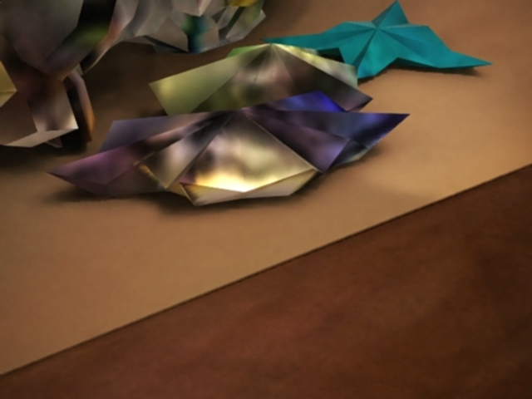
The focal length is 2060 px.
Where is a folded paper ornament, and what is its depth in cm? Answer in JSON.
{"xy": [194, 163], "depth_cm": 53.7}
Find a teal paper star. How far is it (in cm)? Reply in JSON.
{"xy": [372, 43], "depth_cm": 61.6}
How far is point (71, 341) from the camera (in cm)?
49.3
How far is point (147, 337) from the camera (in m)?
0.497
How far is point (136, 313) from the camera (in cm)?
50.3
